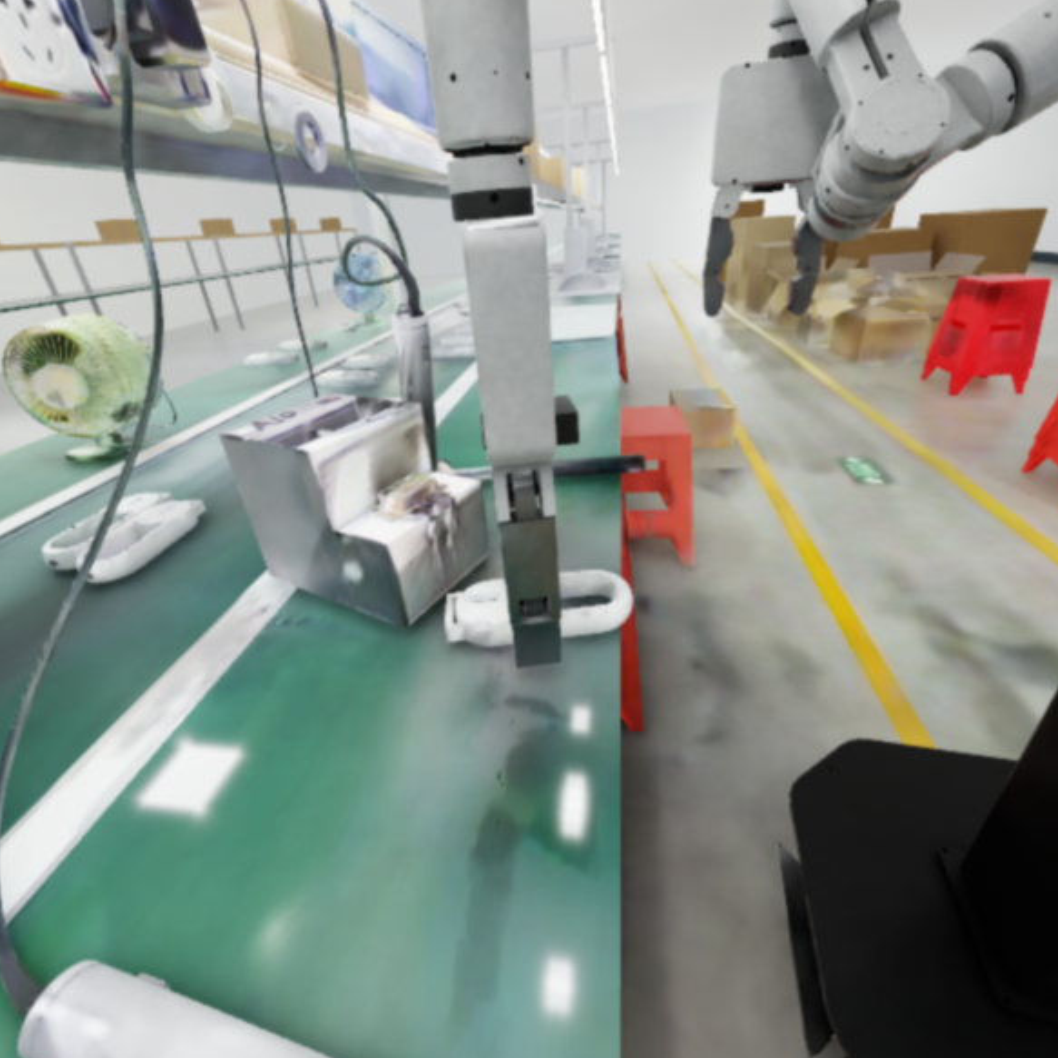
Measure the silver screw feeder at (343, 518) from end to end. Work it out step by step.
Real span ≈ 20.8 cm
Edges: (259, 549), (462, 476)
Span in pixels = √((462 − 259)² + (549 − 476)²) = 216 px
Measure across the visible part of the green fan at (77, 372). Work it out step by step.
Real span ≈ 23.8 cm
Edges: (77, 313), (77, 460)
Span in pixels = 460 − 313 = 147 px
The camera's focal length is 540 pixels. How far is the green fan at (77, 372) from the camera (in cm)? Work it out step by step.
Depth = focal length × real span ÷ span in pixels = 540 × 23.8 ÷ 147 = 87.4 cm
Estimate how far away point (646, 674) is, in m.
1.388
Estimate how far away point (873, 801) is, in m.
0.788
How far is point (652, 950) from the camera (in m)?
0.867
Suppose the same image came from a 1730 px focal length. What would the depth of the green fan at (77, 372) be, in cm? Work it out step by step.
Depth = focal length × real span ÷ span in pixels = 1730 × 23.8 ÷ 147 = 280.1 cm
